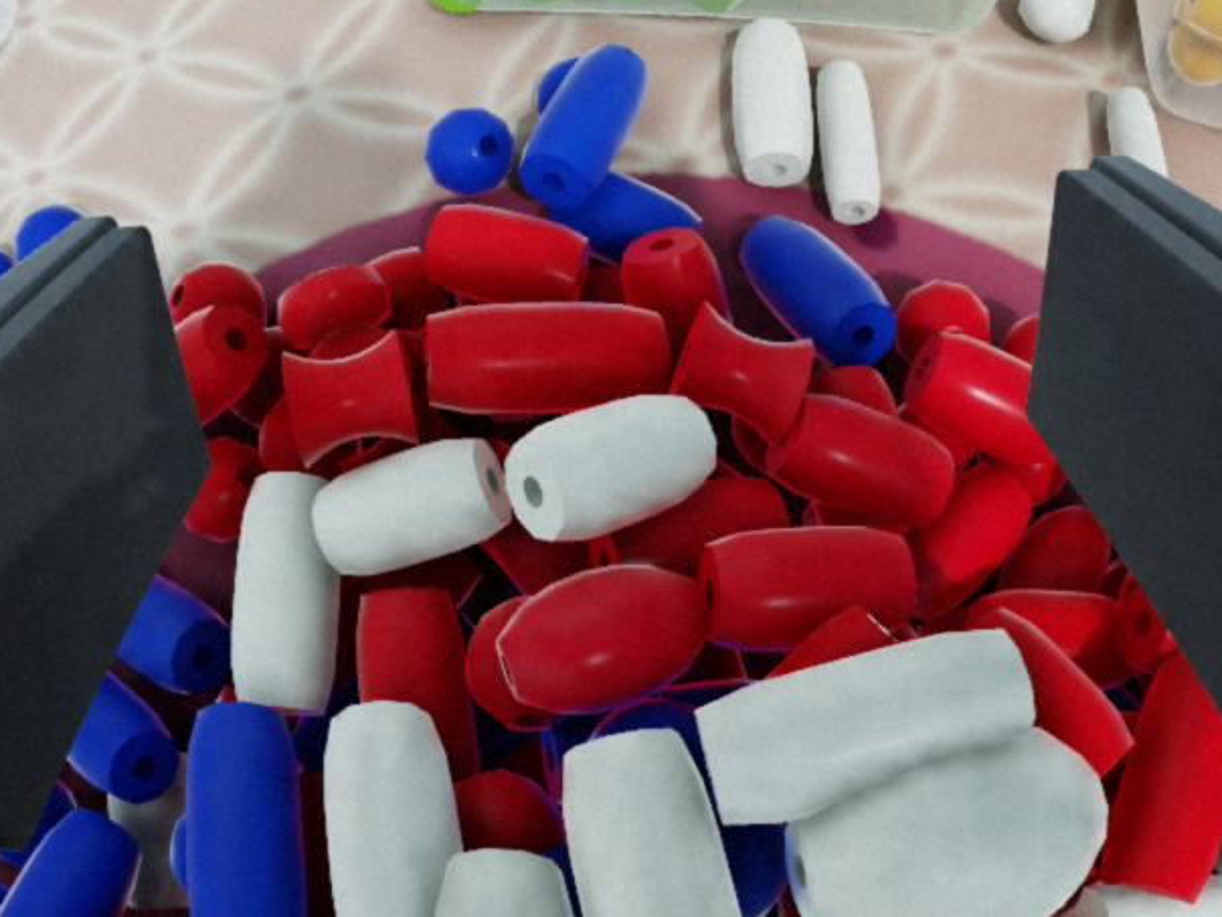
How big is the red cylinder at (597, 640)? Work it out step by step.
Actual size ≈ 2.4 cm
Endpoints: (503, 672), (707, 604)
Apparent size = √((707 − 503)² + (672 − 604)²) = 215 px
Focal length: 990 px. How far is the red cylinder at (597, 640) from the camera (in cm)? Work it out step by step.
Distance = focal length × actual size ÷ apparent size = 990 × 2.4 ÷ 215 = 11.1 cm
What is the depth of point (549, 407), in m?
0.13
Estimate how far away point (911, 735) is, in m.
0.08
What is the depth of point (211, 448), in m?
0.14
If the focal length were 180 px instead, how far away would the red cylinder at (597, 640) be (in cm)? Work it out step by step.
Distance = focal length × actual size ÷ apparent size = 180 × 2.4 ÷ 215 = 2.0 cm
